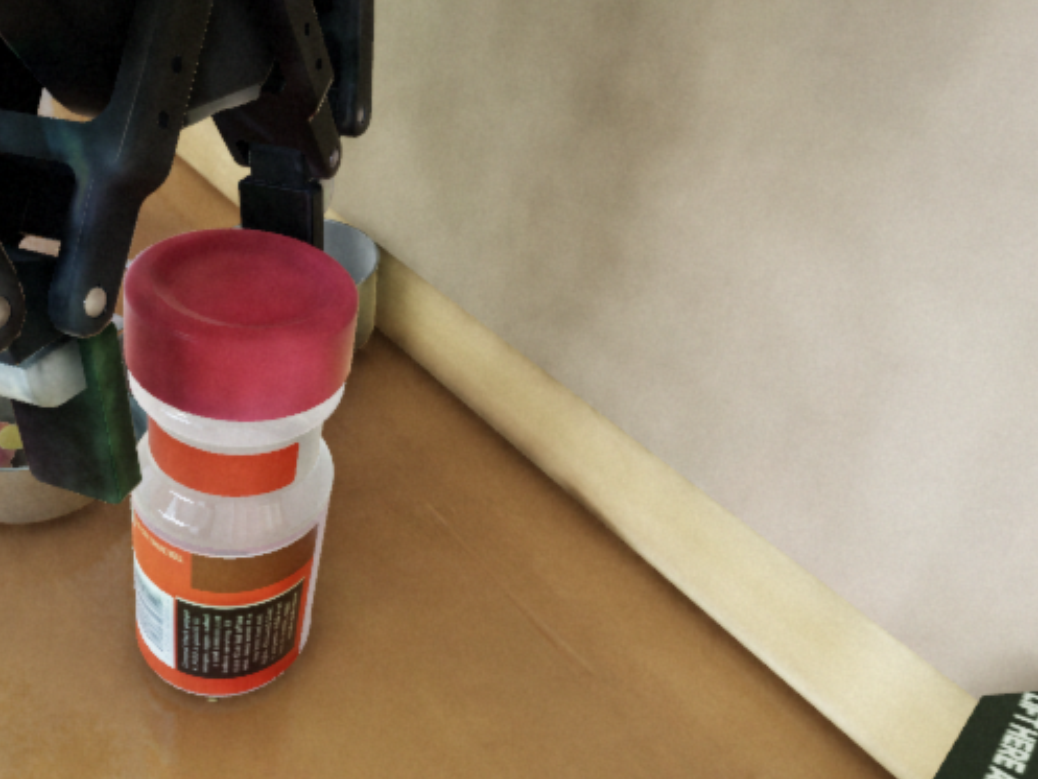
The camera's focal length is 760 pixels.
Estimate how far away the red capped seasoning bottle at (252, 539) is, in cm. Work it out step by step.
Real size: about 4.9 cm
Edges: (131, 533), (321, 543)
Size in pixels = sqrt((321 - 131)^2 + (543 - 533)^2) = 190 px
Depth = focal length * real size / size in pixels = 760 * 4.9 / 190 = 19.6 cm
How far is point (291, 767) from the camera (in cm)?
21.2
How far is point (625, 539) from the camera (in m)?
0.301
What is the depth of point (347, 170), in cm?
38.5
